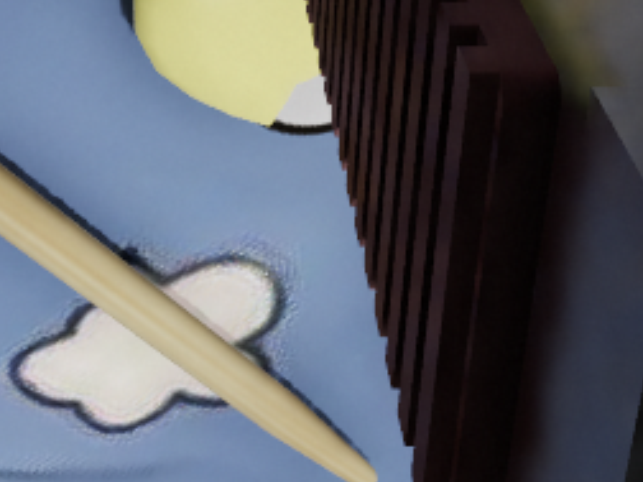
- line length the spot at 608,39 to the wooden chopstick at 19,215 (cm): 11.9
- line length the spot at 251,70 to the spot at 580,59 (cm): 11.0
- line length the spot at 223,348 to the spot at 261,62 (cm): 4.4
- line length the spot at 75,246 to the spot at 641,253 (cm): 13.2
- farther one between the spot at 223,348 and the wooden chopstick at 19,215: spot at 223,348
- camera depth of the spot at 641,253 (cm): 4.6
